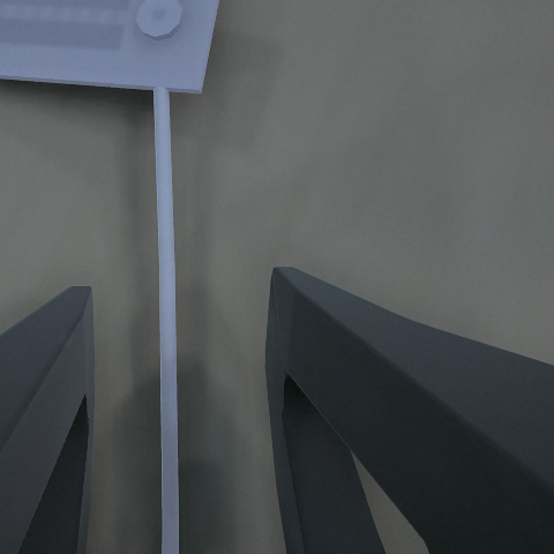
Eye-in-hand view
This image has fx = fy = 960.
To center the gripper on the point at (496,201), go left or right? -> right
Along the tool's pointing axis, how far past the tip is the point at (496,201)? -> 1.0 inches
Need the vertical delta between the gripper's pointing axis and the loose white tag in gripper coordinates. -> 1.0 inches up
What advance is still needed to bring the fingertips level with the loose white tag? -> 1.3 inches
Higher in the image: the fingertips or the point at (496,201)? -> the point at (496,201)
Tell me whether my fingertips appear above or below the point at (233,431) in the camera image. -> above
